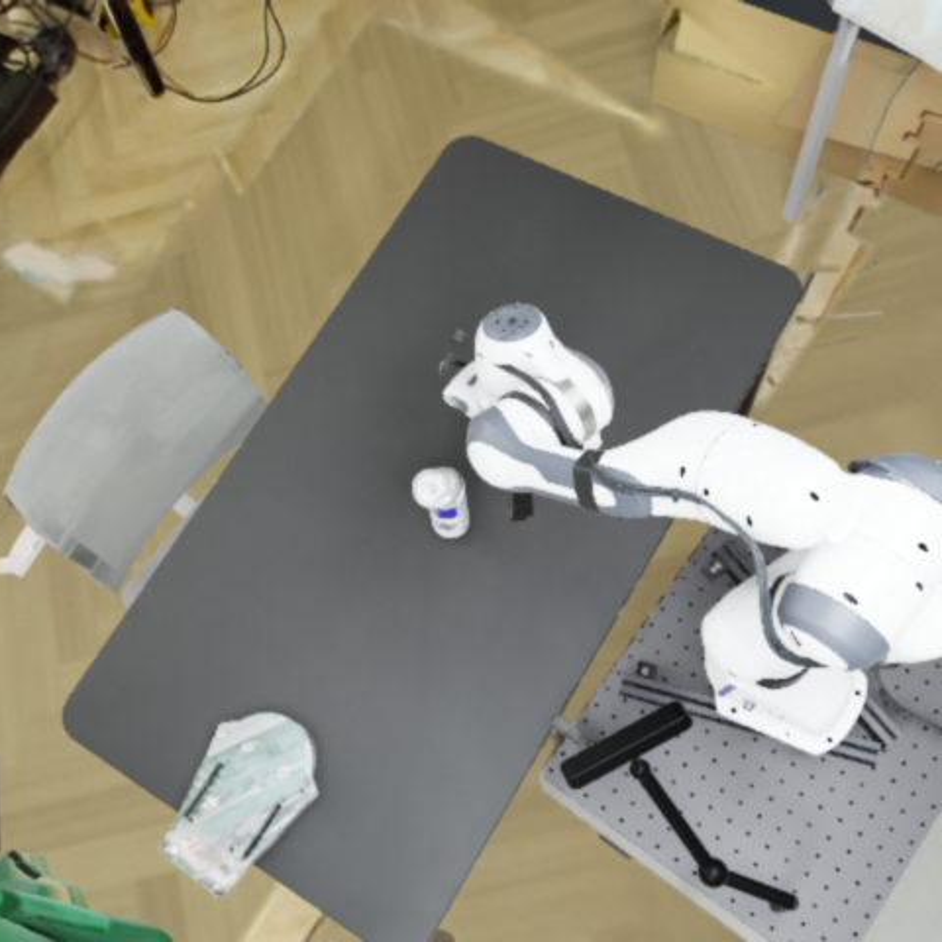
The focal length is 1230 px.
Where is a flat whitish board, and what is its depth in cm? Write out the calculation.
Position in the image: (236, 815)
Endpoints: (174, 864), (300, 725)
Size in the image = sqrt((300 - 174)^2 + (864 - 725)^2) = 188 px
True size ≈ 28.0 cm
Depth = focal length * true size / size in the image = 1230 * 28.0 / 188 = 183.2 cm
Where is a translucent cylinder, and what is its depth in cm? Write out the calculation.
Position in the image: (434, 487)
Endpoints: (412, 488), (461, 488)
Size in the image = 461 - 412 = 49 px
True size ≈ 7.4 cm
Depth = focal length * true size / size in the image = 1230 * 7.4 / 49 = 185.8 cm
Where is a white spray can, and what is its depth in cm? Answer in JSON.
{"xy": [454, 517], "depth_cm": 190.4}
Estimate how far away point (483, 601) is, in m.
1.950
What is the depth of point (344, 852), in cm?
184.5
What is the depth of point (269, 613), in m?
2.002
